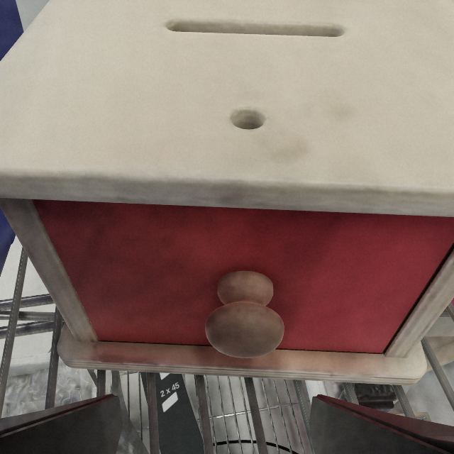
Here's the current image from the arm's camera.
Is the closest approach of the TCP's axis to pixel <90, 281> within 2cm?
No.
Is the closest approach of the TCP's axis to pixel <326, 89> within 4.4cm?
No.
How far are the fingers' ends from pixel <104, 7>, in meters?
Around 0.138m.
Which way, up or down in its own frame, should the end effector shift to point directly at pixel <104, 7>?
Up.
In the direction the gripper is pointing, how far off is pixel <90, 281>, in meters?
Around 0.036m.
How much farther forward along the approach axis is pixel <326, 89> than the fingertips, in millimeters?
Around 38mm.
